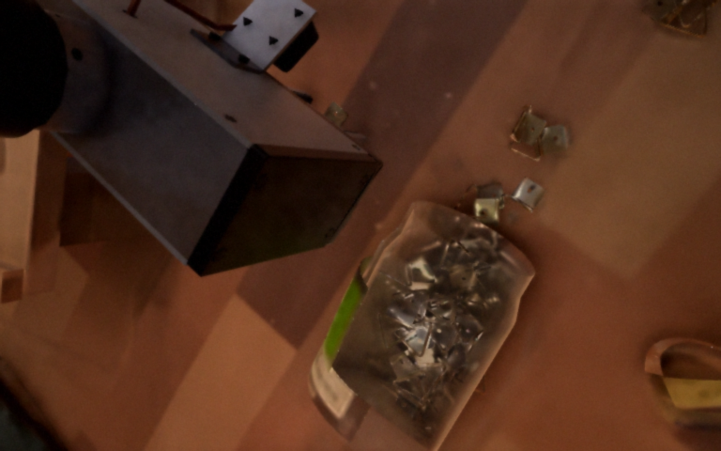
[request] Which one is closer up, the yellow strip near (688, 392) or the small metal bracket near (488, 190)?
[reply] The yellow strip is nearer.
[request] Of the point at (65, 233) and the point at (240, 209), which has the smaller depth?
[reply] Looks like the point at (240, 209).
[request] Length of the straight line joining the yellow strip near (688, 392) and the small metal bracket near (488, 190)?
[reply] Approximately 5.2 inches.
